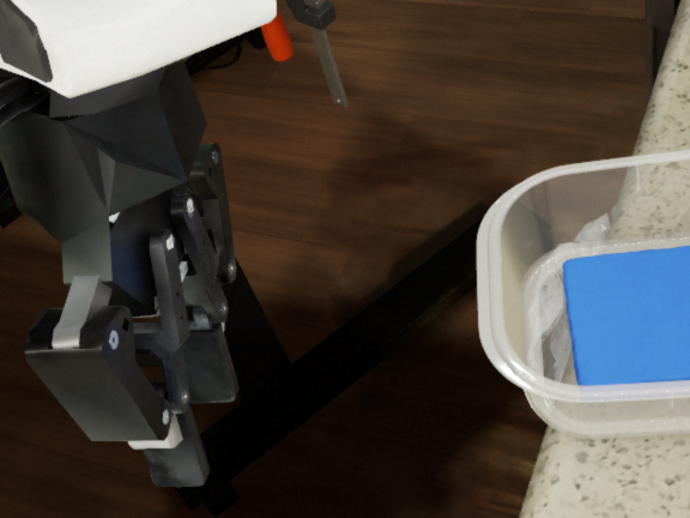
1. camera to the spot at [514, 125] longer than camera to the spot at [278, 422]?
yes
2. Taking 5 feet as the threshold, is the spot at [340, 48] beyond it from the camera?
yes
3. Tell me which of the spot at [507, 35] and the spot at [534, 504] is more distant from the lens.
the spot at [507, 35]
4. is the spot at [234, 113] further away than 14 feet from cam
no
5. Estimate how far from the lens the spot at [491, 22] is.
6.4 feet
6. what's the real distance the spot at [234, 113] to the spot at [507, 35]
1.7 feet
